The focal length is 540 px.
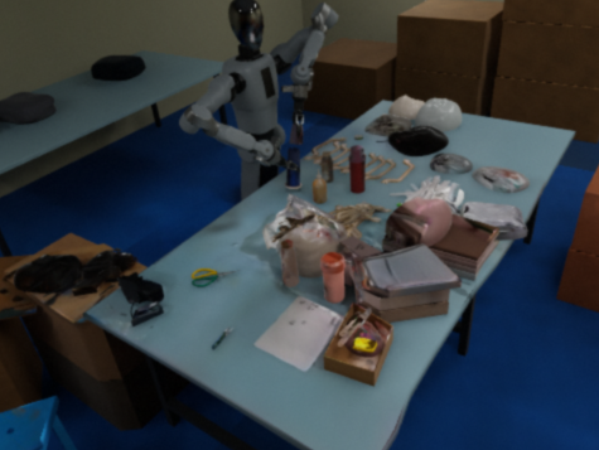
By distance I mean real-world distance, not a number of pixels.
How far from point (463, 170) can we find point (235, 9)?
1378 mm

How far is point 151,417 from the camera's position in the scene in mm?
2531

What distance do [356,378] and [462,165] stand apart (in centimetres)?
147.4

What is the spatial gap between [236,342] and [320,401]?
397mm

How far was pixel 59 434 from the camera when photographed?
2.17 metres

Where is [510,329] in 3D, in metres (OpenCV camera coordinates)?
(1.113, 0.553, 2.843)

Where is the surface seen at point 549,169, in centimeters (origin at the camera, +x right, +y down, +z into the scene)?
(126.7, -28.2, 273.5)

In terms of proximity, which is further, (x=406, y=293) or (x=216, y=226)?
(x=216, y=226)

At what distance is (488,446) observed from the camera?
2.29m

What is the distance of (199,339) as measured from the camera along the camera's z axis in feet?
6.30

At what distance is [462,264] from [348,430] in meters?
0.82

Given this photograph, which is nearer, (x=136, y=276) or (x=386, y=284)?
(x=386, y=284)

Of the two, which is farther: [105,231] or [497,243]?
[105,231]

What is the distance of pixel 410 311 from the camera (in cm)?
189.9

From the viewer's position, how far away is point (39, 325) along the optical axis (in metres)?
2.43

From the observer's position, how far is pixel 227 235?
246.6 cm

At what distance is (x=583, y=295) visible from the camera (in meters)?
2.90
